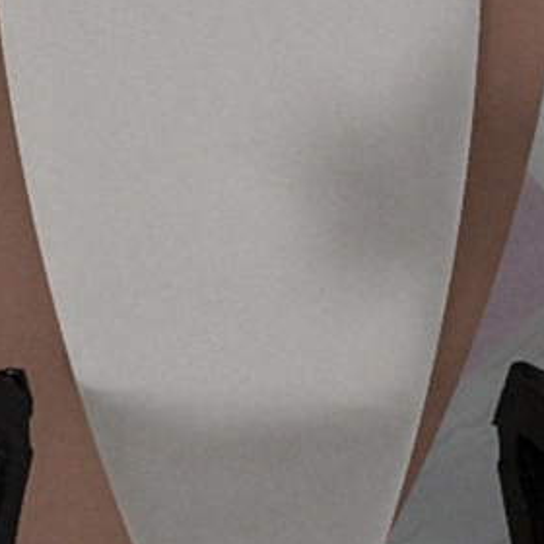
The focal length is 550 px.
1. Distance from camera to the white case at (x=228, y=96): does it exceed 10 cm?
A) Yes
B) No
B
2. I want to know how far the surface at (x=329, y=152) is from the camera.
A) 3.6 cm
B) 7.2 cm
B
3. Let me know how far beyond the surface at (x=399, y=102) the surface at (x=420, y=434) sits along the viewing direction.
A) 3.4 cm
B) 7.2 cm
B
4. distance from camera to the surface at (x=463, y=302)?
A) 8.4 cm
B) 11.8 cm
B
